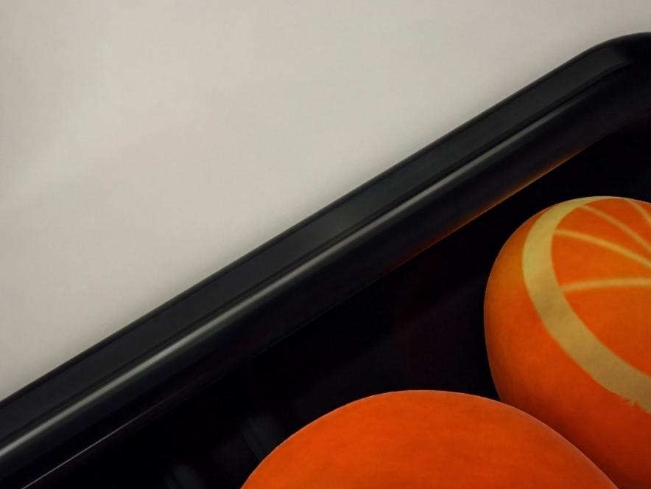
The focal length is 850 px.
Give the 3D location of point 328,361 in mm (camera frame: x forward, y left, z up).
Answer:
(173, -1, -24)

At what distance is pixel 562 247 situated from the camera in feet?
0.486

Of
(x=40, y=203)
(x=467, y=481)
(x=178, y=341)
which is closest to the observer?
(x=467, y=481)

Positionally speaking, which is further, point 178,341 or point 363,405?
point 178,341

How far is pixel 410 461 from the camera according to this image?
0.095 meters

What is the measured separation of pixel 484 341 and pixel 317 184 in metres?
0.048

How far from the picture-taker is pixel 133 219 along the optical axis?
0.552 feet

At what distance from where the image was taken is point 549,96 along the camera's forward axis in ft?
0.515

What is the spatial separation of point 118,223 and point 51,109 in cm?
2.6

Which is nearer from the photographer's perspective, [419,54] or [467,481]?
[467,481]

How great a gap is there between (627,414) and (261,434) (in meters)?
0.069

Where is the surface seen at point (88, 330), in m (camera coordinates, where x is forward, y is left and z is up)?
(0.165, 0.046, -0.017)

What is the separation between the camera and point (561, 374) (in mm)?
139

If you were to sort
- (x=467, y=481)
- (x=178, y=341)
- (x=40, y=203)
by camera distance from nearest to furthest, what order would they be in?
(x=467, y=481), (x=178, y=341), (x=40, y=203)

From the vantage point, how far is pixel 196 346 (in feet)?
0.455

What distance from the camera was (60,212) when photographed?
0.542ft

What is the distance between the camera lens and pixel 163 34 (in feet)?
0.565

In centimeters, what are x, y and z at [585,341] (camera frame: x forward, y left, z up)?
(13.8, -4.2, -1.6)

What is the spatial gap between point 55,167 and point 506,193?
0.283ft

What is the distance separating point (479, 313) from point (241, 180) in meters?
0.057

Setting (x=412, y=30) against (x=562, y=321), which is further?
(x=412, y=30)

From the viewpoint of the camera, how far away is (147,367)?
137 millimetres

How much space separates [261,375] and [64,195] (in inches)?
2.06
